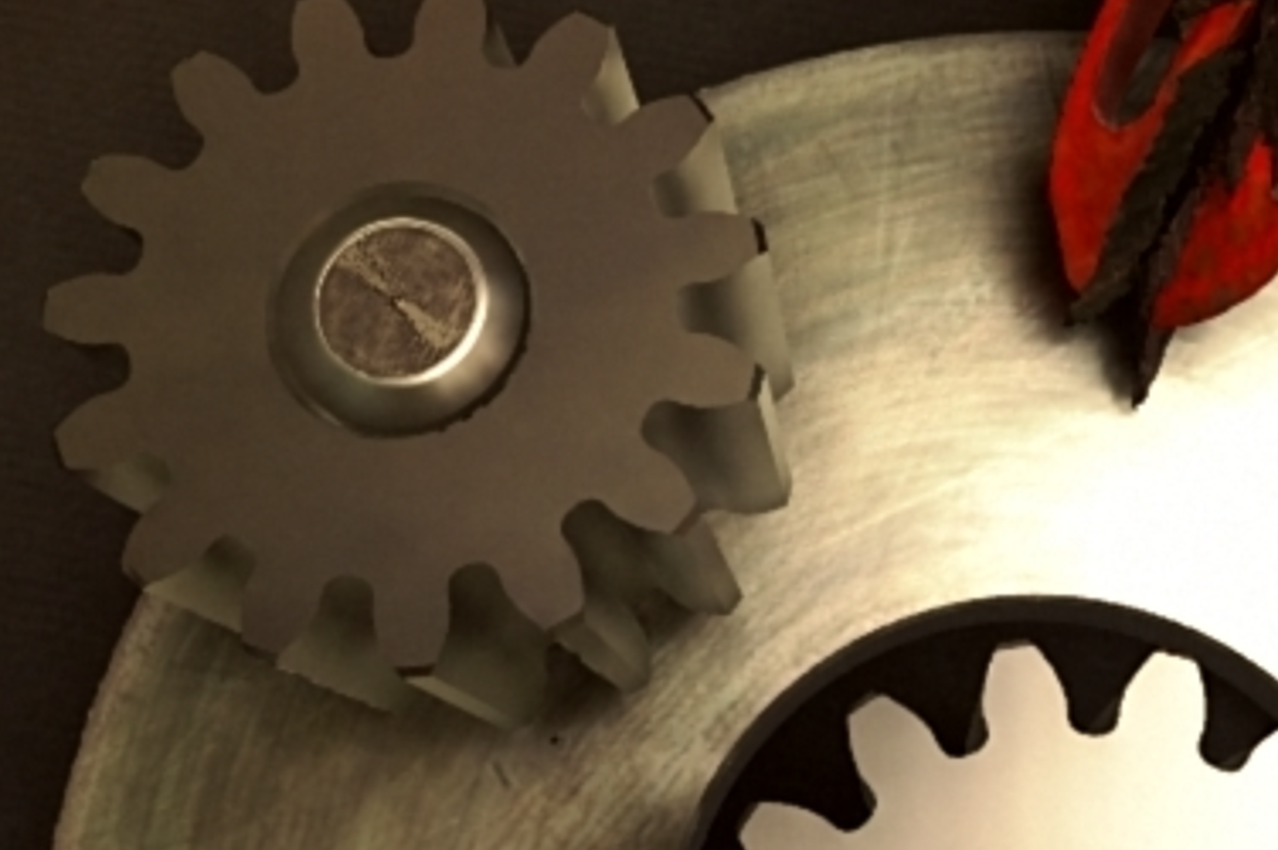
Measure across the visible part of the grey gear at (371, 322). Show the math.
Actual size: about 4.0 cm
Endpoints: (136, 244), (788, 461)
Apparent size = sqrt((788 - 136)^2 + (461 - 244)^2) = 687 px
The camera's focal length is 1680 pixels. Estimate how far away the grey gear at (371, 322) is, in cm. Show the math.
Depth = focal length * actual size / apparent size = 1680 * 4.0 / 687 = 9.8 cm
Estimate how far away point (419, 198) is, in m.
0.10
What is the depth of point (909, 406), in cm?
12.0
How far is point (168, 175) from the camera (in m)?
0.10
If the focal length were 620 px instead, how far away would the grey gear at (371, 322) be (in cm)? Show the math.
Depth = focal length * actual size / apparent size = 620 * 4.0 / 687 = 3.6 cm
